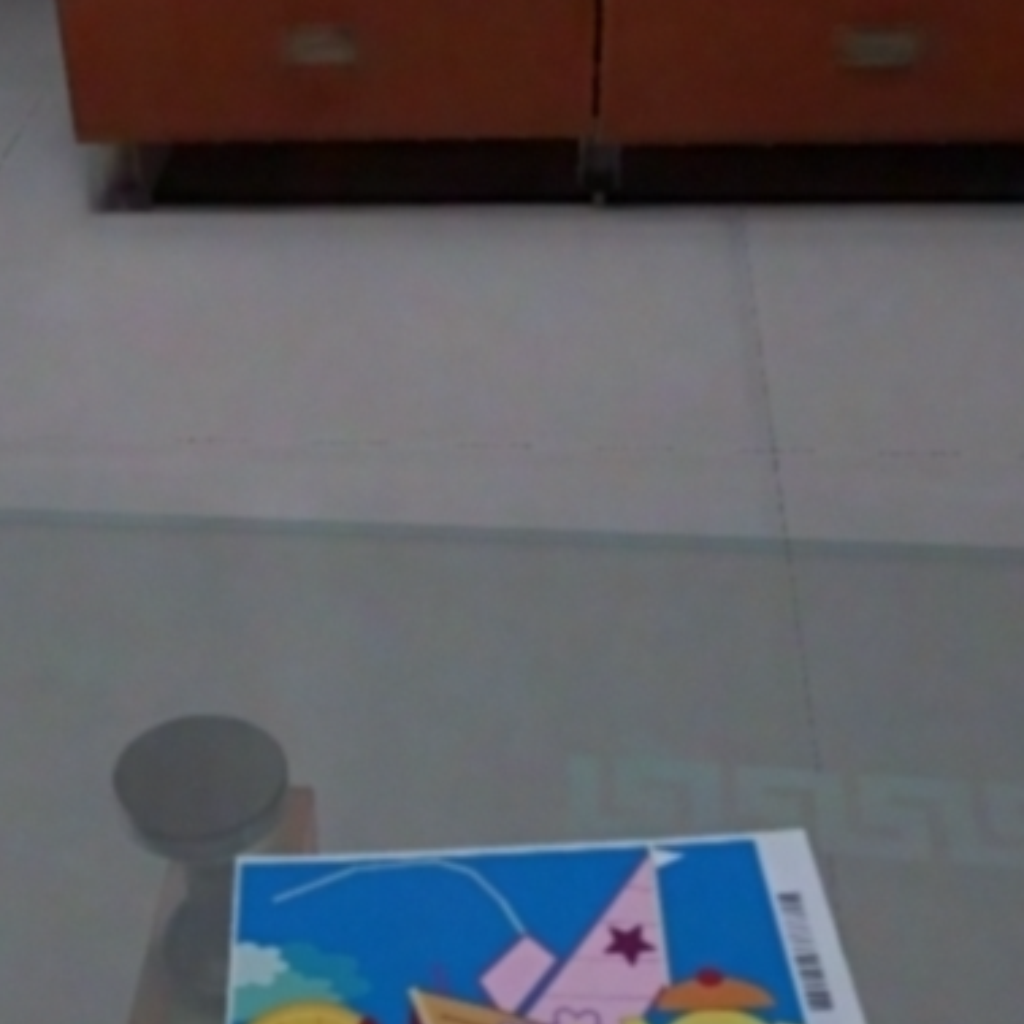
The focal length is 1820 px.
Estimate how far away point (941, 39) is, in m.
1.651
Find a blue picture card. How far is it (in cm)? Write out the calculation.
Position in the image: (467, 1006)
Opposite edges: (227, 1019), (855, 994)
Span in pixels = √((855 − 227)² + (1019 − 994)²) = 628 px
Real span ≈ 16.8 cm
Depth = focal length × real span / span in pixels = 1820 × 16.8 / 628 = 48.7 cm
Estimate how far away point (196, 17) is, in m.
1.744
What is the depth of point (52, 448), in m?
1.535
